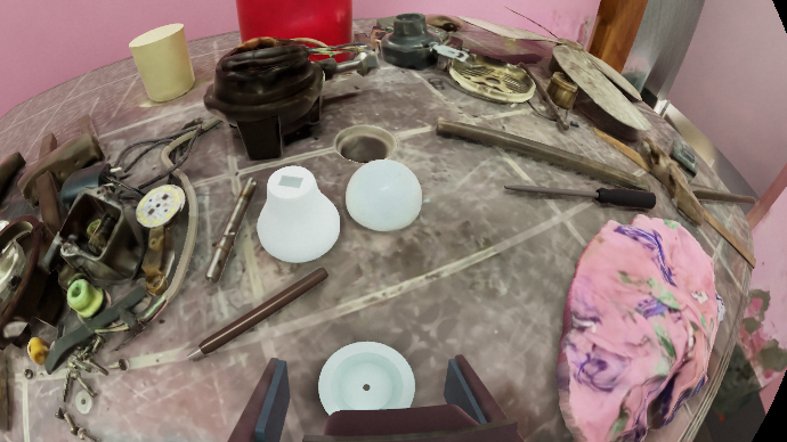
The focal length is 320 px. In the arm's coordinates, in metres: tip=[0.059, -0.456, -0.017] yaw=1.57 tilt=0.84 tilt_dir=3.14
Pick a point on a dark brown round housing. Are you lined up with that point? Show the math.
Dark brown round housing: at (45, 300)
Where the gripper would land, going straight down: (363, 393)
Gap right in the picture ≈ -0.240 m
Gap up in the picture ≈ 0.026 m
Picture right, in the arm's axes = (cos(yaw), sin(yaw)) = (cos(1.57), sin(1.57)) = (0.001, 1.000)
Picture up, in the arm's axes = (-sin(yaw), cos(yaw)) = (-1.000, 0.001)
Move = gap right × picture right + gap up × picture up = -0.240 × (0.001, 1.000) + 0.026 × (-1.000, 0.001) = (-0.026, -0.240) m
Goal = tip + move = (0.059, -0.456) + (-0.026, -0.240) = (0.033, -0.696) m
Length of the move = √((-0.026)² + (-0.240)²) = 0.241 m
Lined up (within 0.02 m)? 0.241 ≥ 0.02, so no
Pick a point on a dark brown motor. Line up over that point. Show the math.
Dark brown motor: at (248, 96)
Where the gripper would land, going straight down: (363, 393)
Gap right in the picture ≈ -0.085 m
Gap up in the picture ≈ 0.189 m
Picture right, in the arm's axes = (cos(yaw), sin(yaw)) = (cos(1.57), sin(1.57)) = (0.001, 1.000)
Picture up, in the arm's axes = (-sin(yaw), cos(yaw)) = (-1.000, 0.001)
Move = gap right × picture right + gap up × picture up = -0.085 × (0.001, 1.000) + 0.189 × (-1.000, 0.001) = (-0.189, -0.085) m
Goal = tip + move = (0.059, -0.456) + (-0.189, -0.085) = (-0.130, -0.541) m
Length of the move = √((-0.189)² + (-0.085)²) = 0.207 m
Already lined up (within 0.02 m)? 0.207 ≥ 0.02, so no
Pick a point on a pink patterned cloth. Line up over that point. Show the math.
Pink patterned cloth: at (614, 320)
Where the gripper would land, going straight down: (363, 393)
Gap right in the picture ≈ 0.165 m
Gap up in the picture ≈ 0.017 m
Picture right, in the arm's axes = (cos(yaw), sin(yaw)) = (cos(1.57), sin(1.57)) = (0.001, 1.000)
Picture up, in the arm's axes = (-sin(yaw), cos(yaw)) = (-1.000, 0.001)
Move = gap right × picture right + gap up × picture up = 0.165 × (0.001, 1.000) + 0.017 × (-1.000, 0.001) = (-0.017, 0.165) m
Goal = tip + move = (0.059, -0.456) + (-0.017, 0.165) = (0.042, -0.291) m
Length of the move = √((-0.017)² + 0.165²) = 0.166 m
Already lined up (within 0.02 m)? 0.166 ≥ 0.02, so no
